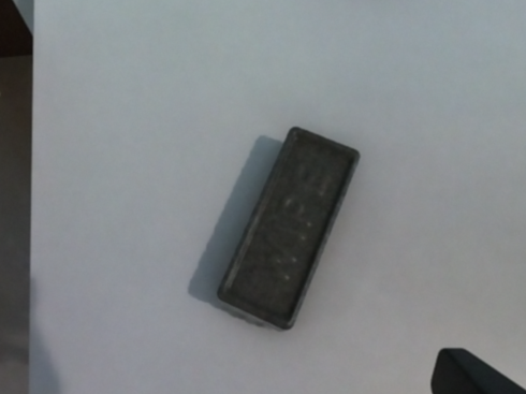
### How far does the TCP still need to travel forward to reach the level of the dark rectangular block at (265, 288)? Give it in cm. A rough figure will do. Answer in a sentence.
Ignoring sideways offset, the dark rectangular block is ahead of the fingertips along the gripper's axis by 18 centimeters.

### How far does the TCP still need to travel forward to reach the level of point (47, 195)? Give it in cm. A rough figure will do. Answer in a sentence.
Ignoring sideways offset, point (47, 195) is ahead of the fingertips along the gripper's axis by 25 centimeters.

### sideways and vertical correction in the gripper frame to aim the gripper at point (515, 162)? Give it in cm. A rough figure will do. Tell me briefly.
Shift 22 centimeters right and 6 centimeters down.

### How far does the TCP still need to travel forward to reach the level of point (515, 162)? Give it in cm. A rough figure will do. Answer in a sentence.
Ignoring sideways offset, point (515, 162) is ahead of the fingertips along the gripper's axis by 26 centimeters.

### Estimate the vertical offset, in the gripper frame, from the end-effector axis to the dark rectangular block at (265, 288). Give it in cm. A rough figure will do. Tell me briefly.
Shift 11 centimeters down.

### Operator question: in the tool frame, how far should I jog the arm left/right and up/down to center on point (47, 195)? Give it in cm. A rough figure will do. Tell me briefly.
Move the gripper 11 centimeters left and 8 centimeters down.

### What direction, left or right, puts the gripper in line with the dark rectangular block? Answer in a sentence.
In this image, the dark rectangular block sits on the gripper's right.

